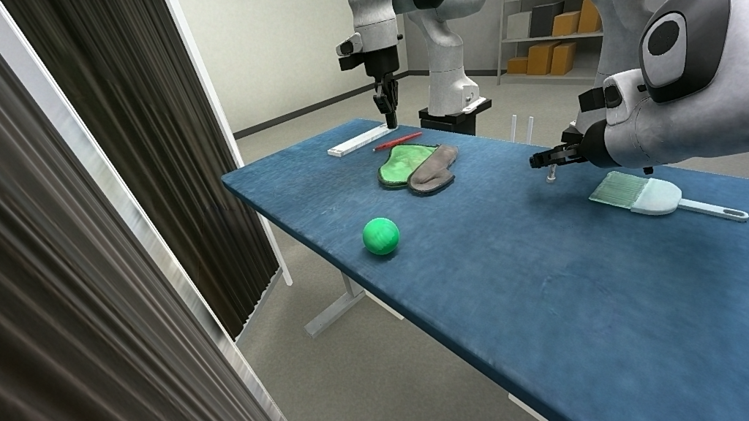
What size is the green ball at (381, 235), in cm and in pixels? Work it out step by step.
Physical size ≈ 6.1 cm
Endpoints: (381, 217), (381, 254)
Apparent size = 254 - 217 = 37 px
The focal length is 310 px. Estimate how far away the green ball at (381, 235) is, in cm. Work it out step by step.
Depth = focal length × physical size / apparent size = 310 × 6.1 / 37 = 51.1 cm
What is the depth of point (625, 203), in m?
0.526
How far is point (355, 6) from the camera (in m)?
0.584
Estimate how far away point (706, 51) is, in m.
0.292
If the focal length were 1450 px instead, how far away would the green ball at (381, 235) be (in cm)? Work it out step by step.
Depth = focal length × physical size / apparent size = 1450 × 6.1 / 37 = 239.1 cm
